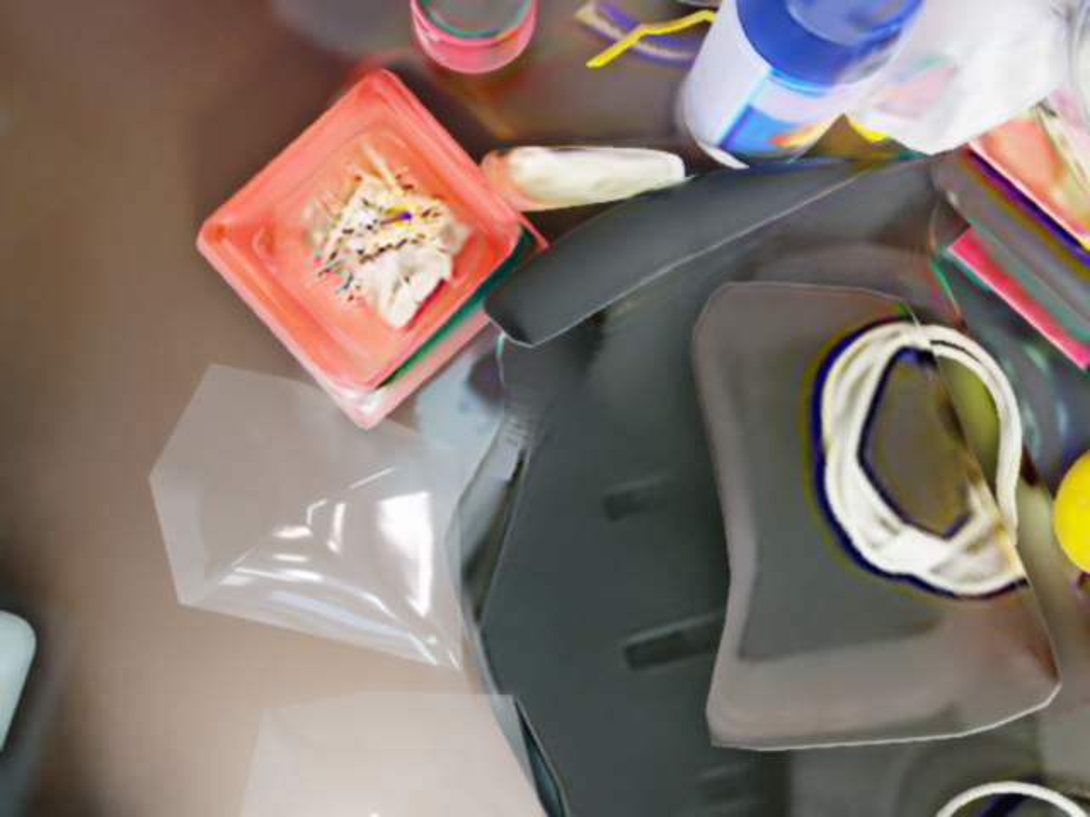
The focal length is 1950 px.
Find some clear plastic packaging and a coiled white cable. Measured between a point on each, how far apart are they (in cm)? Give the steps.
Clear plastic packaging: pixel (252, 480), depth ≈ 77.5 cm
Coiled white cable: pixel (1005, 405), depth ≈ 79.9 cm
Gap in the image plane ≈ 30.6 cm
Depth gap = 79.9 - 77.5 = 2.4 cm
Total distance = √(gap in the image plane² + depth gap²) = √(30.6² + 2.4²) = 30.7 cm
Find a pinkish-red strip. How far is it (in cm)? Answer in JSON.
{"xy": [1043, 302], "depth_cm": 79.8}
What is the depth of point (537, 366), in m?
0.801
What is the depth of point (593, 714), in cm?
79.7
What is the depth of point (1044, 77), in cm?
69.2
